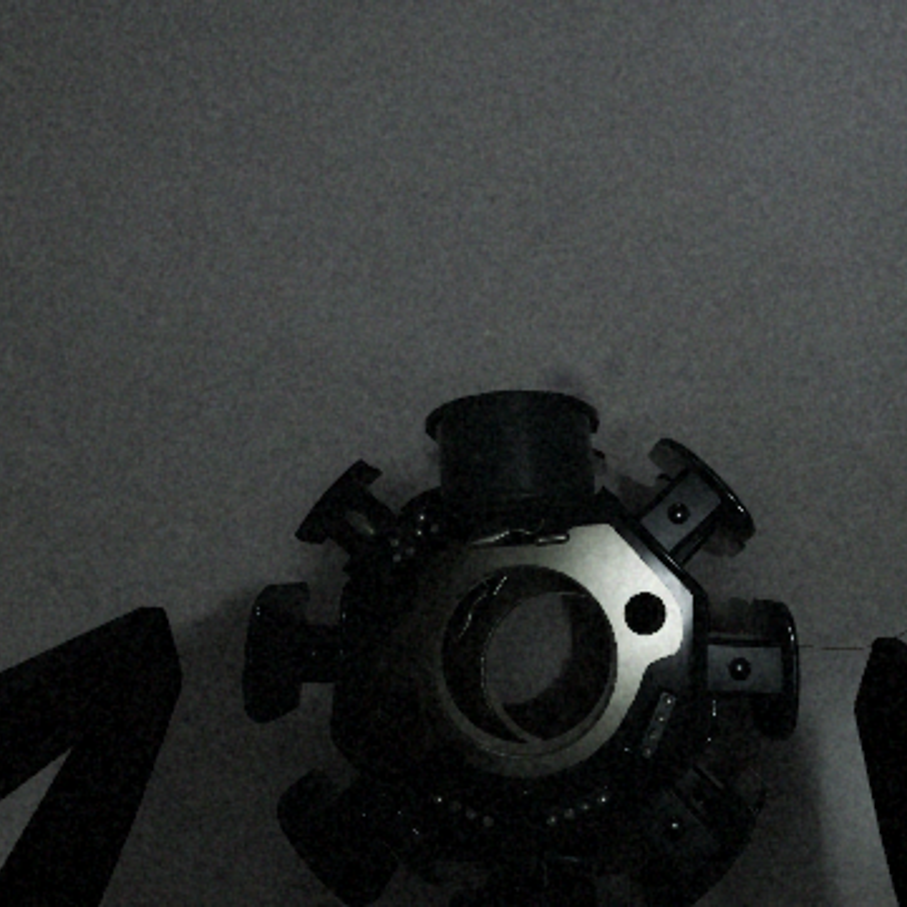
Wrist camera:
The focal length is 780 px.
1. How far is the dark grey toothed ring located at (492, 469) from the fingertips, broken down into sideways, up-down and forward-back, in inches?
0.2 in to the left; 0.7 in up; 0.8 in forward
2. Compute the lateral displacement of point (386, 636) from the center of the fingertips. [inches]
0.9 in to the left
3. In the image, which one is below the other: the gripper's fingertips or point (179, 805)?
Point (179, 805)
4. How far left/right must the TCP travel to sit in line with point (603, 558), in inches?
0.5 in to the right
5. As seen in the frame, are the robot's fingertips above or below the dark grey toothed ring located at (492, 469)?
Below
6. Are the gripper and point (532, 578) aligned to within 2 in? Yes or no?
Yes
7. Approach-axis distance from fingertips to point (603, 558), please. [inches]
0.9 in
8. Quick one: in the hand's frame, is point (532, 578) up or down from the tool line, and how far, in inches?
0.7 in down
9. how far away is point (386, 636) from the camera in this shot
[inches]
4.9 in
